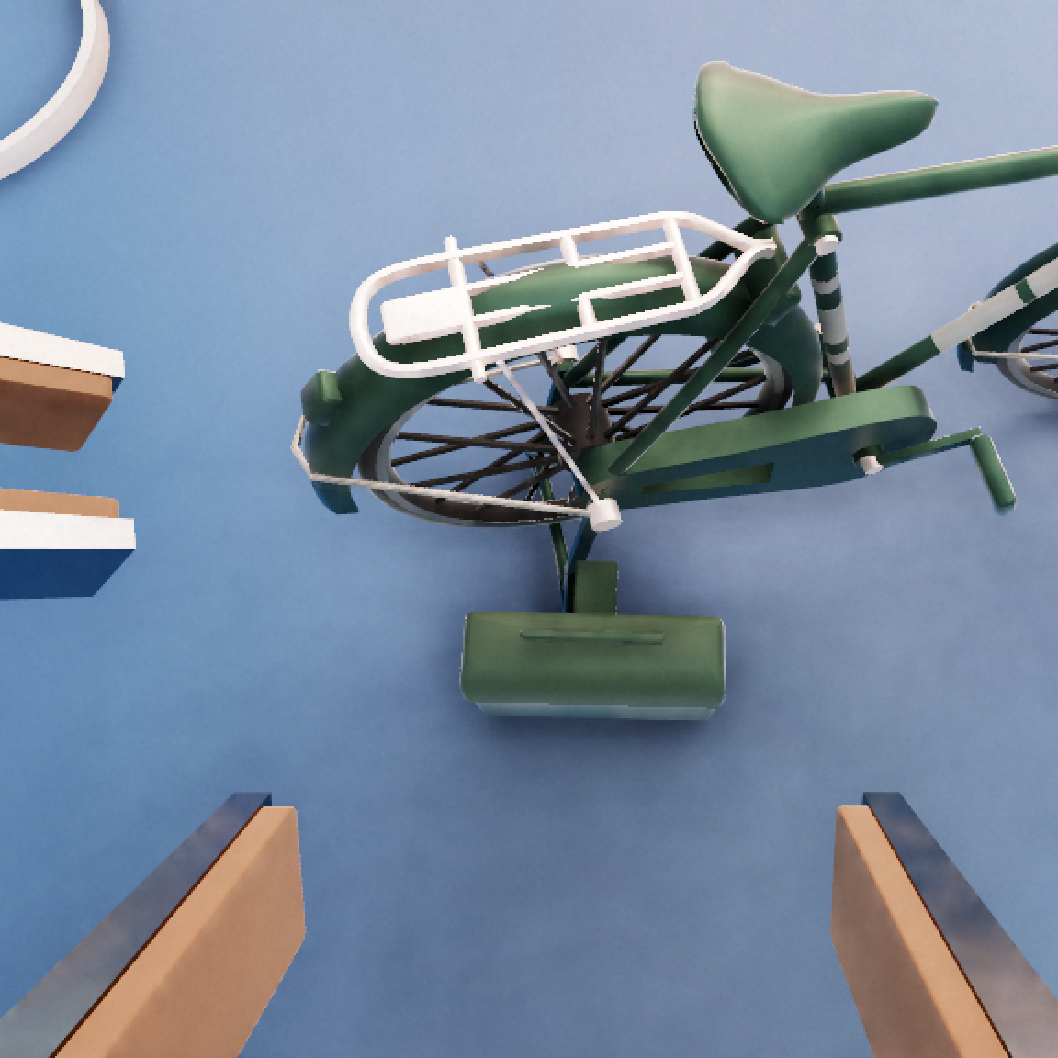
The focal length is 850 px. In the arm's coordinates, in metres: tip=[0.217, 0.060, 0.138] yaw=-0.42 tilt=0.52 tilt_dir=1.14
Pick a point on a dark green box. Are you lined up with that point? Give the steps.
Dark green box: pixel (575, 654)
Going straight down, the gripper lands at: (589, 850)
Gap right in the picture ~ -0.002 m
Gap up in the picture ~ 0.029 m
Picture right, in the arm's axes = (cos(yaw), sin(yaw)) = (cos(-0.42), sin(-0.42)) = (0.913, -0.408)
Picture up, in the arm's axes = (-sin(yaw), cos(yaw)) = (0.408, 0.913)
Move = gap right * picture right + gap up * picture up = -0.002 * (0.913, -0.408) + 0.029 * (0.408, 0.913) = (0.010, 0.027) m
Target = tip + move = (0.217, 0.060) + (0.010, 0.027) = (0.227, 0.087) m
Length of the move = sqrt(0.010**2 + 0.027**2) = 0.029 m
Lined up (within 0.02 m)? 0.029 >= 0.02, so no
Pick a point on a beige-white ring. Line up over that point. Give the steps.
Beige-white ring: pixel (79, 85)
Going straight down, the gripper lands at: (589, 850)
Gap right in the picture ~ -0.120 m
Gap up in the picture ~ 0.168 m
Picture right, in the arm's axes = (cos(yaw), sin(yaw)) = (cos(-0.42), sin(-0.42)) = (0.913, -0.408)
Picture up, in the arm's axes = (-sin(yaw), cos(yaw)) = (0.408, 0.913)
Move = gap right * picture right + gap up * picture up = -0.120 * (0.913, -0.408) + 0.168 * (0.408, 0.913) = (-0.041, 0.202) m
Target = tip + move = (0.217, 0.060) + (-0.041, 0.202) = (0.176, 0.262) m
Length of the move = sqrt((-0.041)**2 + 0.202**2) = 0.206 m
Lined up before the move (within 0.02 m)? 0.206 >= 0.02, so no
